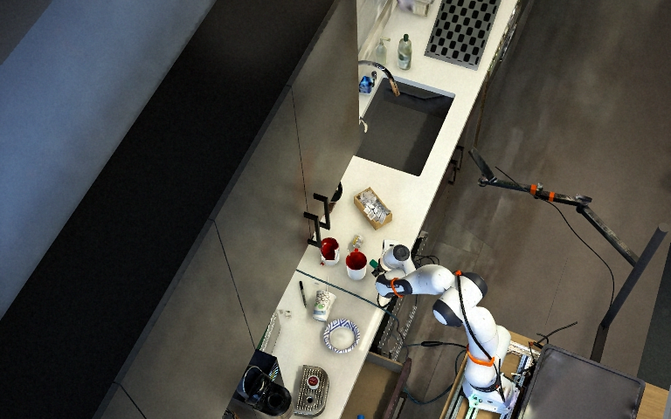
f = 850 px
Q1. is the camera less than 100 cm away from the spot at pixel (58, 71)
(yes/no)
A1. no

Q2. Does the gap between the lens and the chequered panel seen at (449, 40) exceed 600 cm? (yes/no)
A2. no

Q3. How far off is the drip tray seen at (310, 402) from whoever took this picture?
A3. 336 cm

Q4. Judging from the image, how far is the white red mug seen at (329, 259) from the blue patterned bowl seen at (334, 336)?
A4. 36 cm

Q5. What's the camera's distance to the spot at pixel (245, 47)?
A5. 244 cm

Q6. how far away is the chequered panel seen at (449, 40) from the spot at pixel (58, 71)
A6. 278 cm

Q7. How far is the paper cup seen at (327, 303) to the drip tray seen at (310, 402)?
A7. 42 cm

